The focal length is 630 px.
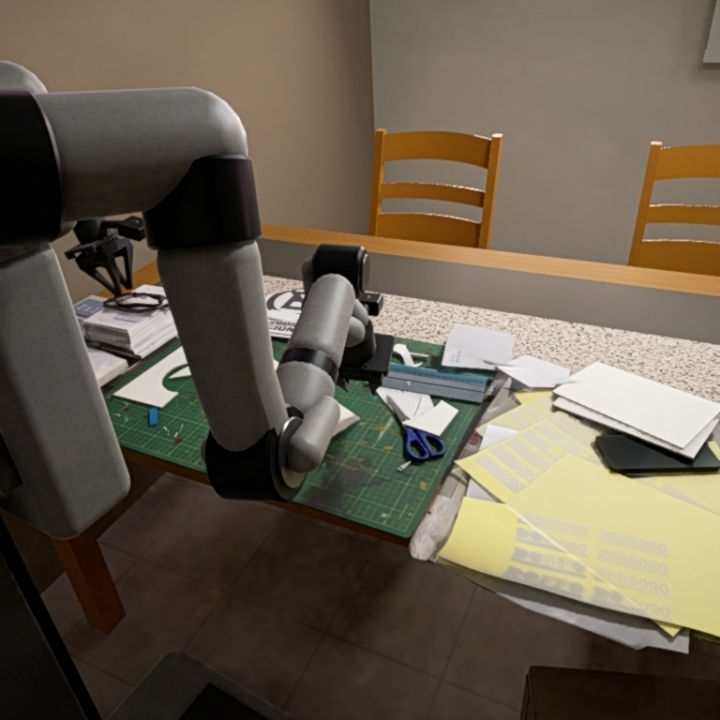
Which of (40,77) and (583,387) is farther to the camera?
(40,77)

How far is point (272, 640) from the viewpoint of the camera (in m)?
1.477

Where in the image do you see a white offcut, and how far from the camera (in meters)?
[442, 415], 0.955 meters

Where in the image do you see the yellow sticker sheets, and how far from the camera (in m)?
(550, 438), 0.896 m

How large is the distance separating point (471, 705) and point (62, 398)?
3.770 ft

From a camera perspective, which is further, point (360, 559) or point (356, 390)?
point (360, 559)

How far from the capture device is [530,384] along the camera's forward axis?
0.999m

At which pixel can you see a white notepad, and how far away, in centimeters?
[125,349], 115.9 centimeters

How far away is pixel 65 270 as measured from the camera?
151.0 centimetres

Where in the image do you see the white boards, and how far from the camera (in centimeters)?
(689, 453), 83.4 centimeters

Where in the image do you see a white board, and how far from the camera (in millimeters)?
(605, 392), 968 millimeters

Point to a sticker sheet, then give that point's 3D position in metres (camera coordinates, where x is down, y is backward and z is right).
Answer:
(636, 559), at (0.224, -0.709, 0.310)

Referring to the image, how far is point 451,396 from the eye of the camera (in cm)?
100.0

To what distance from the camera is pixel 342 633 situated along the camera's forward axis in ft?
4.870

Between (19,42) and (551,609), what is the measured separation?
1439 millimetres

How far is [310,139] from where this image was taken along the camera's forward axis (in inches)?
96.02

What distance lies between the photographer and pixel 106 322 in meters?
1.161

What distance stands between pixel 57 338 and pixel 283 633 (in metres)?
1.170

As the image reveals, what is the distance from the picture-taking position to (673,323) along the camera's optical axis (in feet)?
3.842

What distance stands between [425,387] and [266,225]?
903 millimetres

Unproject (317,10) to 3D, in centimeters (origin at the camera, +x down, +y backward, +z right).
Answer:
(-128.0, -231.5, -15.6)

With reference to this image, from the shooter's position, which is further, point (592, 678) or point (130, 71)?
point (130, 71)

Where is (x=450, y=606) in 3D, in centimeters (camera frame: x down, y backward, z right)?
(59.7, -153.1, 21.9)
